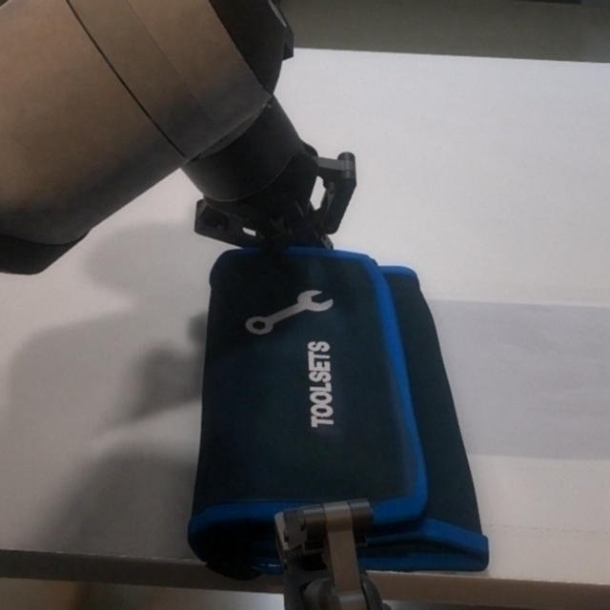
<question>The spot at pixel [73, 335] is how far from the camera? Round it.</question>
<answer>21 inches.</answer>
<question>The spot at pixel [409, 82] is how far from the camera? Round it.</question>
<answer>37 inches.</answer>
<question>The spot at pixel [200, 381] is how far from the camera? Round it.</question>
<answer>20 inches.</answer>
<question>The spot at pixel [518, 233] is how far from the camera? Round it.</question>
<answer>26 inches.</answer>
